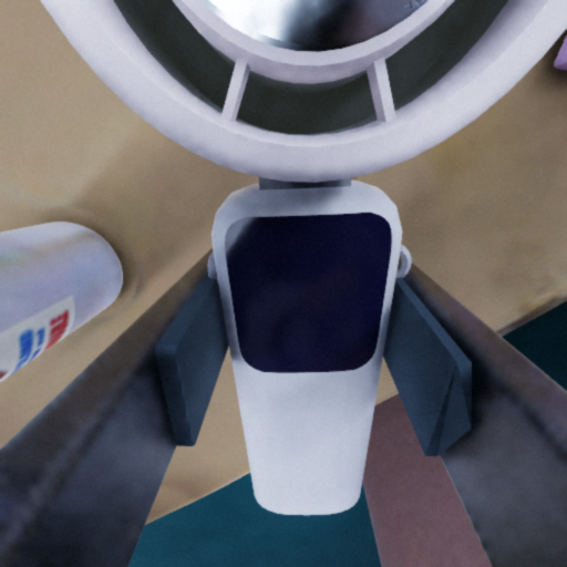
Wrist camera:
Operator: For pixel x=135, y=518 and pixel x=446, y=288, whose distance to the camera is larger?
Robot: pixel x=446, y=288
Operator: Given pixel x=318, y=96 and pixel x=495, y=206, return the one farther from the camera.
Robot: pixel x=495, y=206
Operator: depth from camera for pixel x=123, y=271
Round it.
Robot: 20 cm
Operator: Which is nearer to us in this shot, pixel x=203, y=251 or pixel x=374, y=414?
Robot: pixel x=203, y=251
Operator: If you stretched a string from pixel x=123, y=271 straight to pixel x=203, y=251, how long would it be? Round it.
Robot: 6 cm
